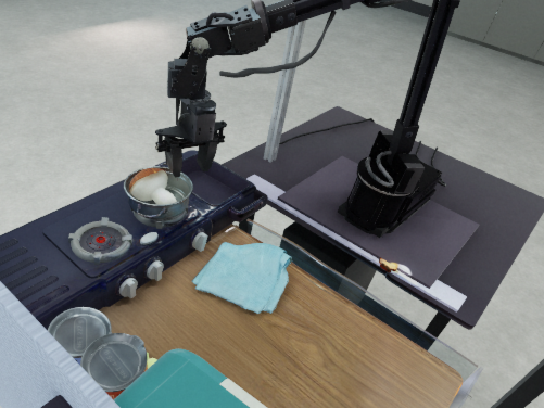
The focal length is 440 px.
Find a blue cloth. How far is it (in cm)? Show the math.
Position in the image: (265, 270)
Edge pixels: (211, 257), (284, 287)
Size in the image = √((284 − 211)² + (287 − 257)²) = 79 px
Actual size ≈ 12.0 cm
Depth = focal length × actual size / size in the image = 440 × 12.0 / 79 = 66.8 cm
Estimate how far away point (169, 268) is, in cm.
65.5
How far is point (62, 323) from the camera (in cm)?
50.5
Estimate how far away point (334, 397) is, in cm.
53.1
